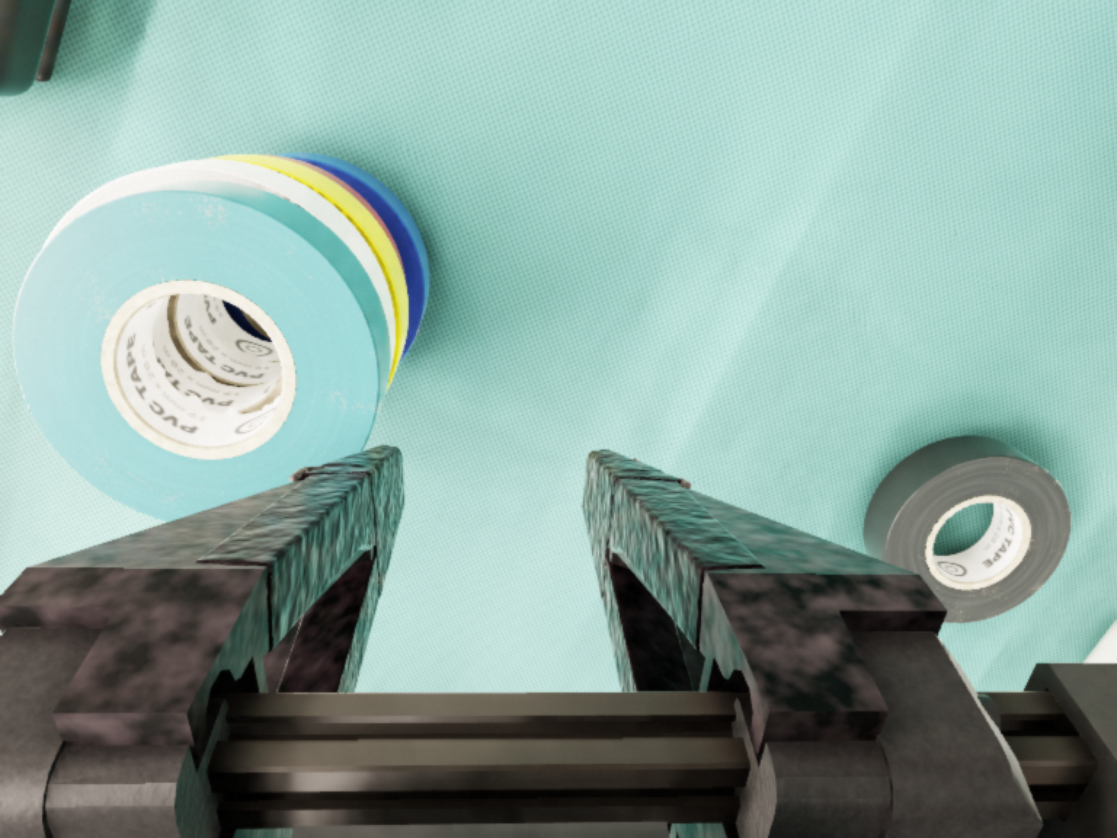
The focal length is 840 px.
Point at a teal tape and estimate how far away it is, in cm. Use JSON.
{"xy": [271, 256], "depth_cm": 15.9}
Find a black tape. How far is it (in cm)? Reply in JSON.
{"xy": [940, 480], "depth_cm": 28.4}
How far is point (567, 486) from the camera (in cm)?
29.8
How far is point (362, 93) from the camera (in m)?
0.247
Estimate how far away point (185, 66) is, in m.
0.241
